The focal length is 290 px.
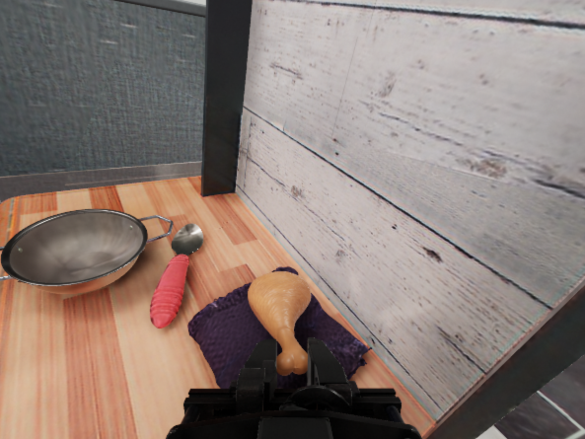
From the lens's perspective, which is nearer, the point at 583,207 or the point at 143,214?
the point at 583,207

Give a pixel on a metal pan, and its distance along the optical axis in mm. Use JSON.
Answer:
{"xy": [104, 240], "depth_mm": 276}

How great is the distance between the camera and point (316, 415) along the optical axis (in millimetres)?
116

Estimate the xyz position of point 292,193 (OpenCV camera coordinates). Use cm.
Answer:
(0.0, -2.6, 29.2)

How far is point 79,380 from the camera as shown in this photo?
0.182m

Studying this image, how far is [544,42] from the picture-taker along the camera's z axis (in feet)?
0.394

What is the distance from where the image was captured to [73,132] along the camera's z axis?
1.196 feet

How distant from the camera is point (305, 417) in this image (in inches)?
4.55

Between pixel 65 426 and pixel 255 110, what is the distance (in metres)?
0.301

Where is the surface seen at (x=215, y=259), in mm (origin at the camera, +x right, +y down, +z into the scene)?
(-79, 41, 292)

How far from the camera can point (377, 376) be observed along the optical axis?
0.223m

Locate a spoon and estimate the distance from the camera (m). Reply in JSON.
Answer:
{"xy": [183, 242], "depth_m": 0.301}

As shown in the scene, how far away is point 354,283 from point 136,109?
14.55 inches

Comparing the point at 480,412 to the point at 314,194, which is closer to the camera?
the point at 480,412

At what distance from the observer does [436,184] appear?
169mm

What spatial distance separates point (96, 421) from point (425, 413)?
8.36 inches

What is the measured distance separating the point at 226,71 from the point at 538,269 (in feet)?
1.022

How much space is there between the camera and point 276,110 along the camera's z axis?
0.287 metres

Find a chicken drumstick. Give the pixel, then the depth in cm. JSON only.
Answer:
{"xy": [279, 298], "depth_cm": 20.1}
